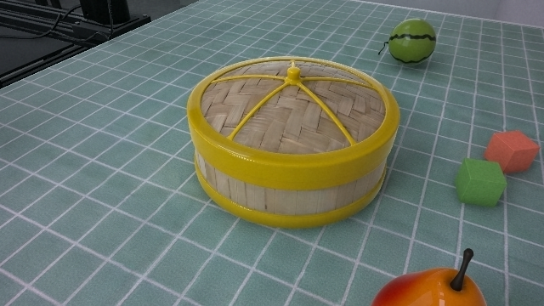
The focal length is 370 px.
Q1. How wide is the green striped watermelon where the fingers would close on it? A rough figure will do. Tell me briefly.
A1. 3 in or so.

Q2. What's the 3D distance the green striped watermelon at (x=409, y=49) to the green block at (x=468, y=183)? A rough figure will do. Tell me briefly.
A2. About 12 in apart.

